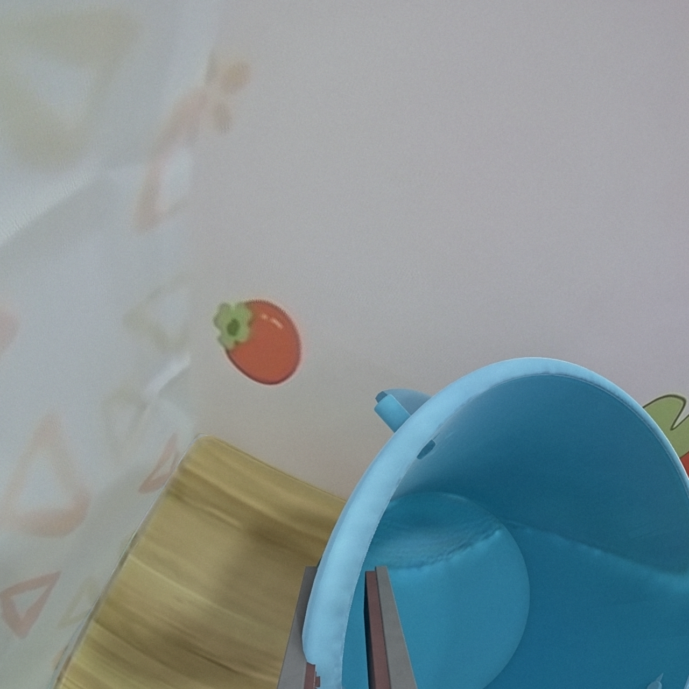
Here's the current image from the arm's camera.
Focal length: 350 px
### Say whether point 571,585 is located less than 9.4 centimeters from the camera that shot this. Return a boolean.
False

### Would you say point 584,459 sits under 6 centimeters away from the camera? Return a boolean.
False

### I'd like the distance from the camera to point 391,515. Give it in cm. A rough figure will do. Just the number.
21

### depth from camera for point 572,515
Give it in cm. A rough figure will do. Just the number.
17

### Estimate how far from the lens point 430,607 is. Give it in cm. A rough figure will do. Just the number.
17

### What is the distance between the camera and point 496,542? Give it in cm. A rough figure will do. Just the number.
21

